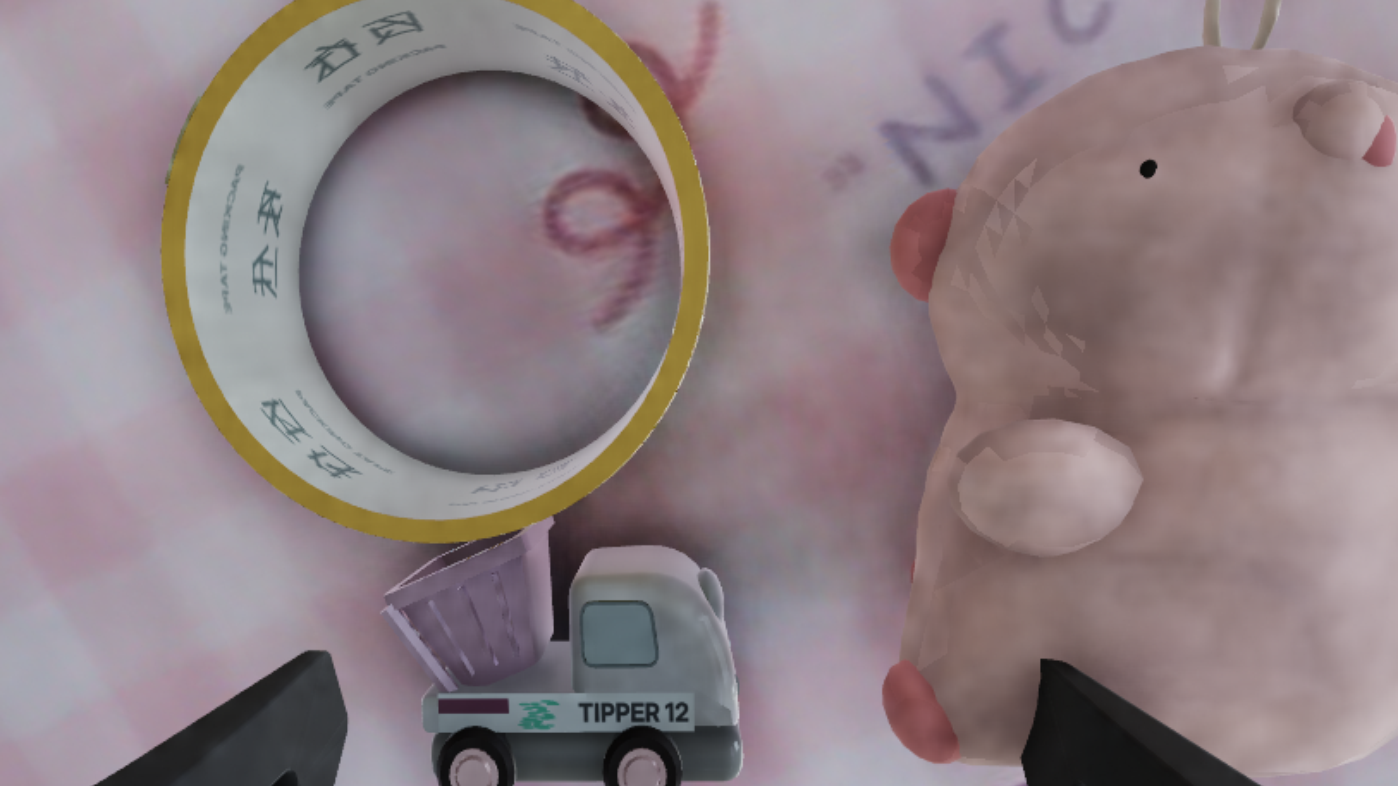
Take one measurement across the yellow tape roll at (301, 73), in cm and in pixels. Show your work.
Actual size ~ 8.3 cm
Edges: (160, 251), (710, 251)
Size in pixels = 710 - 160 = 550 px
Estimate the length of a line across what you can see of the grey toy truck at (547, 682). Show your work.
Actual size ~ 5.4 cm
Edges: (423, 721), (725, 627)
Size in pixels = sqrt((725 - 423)**2 + (721 - 627)**2) = 316 px
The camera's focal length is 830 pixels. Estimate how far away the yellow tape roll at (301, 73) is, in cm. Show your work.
Distance from the camera = focal length * actual size / size in pixels = 830 * 8.3 / 550 = 12.5 cm
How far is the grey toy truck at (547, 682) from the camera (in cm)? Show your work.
Distance from the camera = focal length * actual size / size in pixels = 830 * 5.4 / 316 = 14.2 cm
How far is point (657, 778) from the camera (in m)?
0.140
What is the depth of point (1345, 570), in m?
0.090
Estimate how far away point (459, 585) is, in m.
0.142
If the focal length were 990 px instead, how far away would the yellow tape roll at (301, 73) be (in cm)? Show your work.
Distance from the camera = focal length * actual size / size in pixels = 990 * 8.3 / 550 = 14.9 cm
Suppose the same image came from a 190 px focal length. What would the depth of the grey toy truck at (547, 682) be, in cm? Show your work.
Distance from the camera = focal length * actual size / size in pixels = 190 * 5.4 / 316 = 3.2 cm
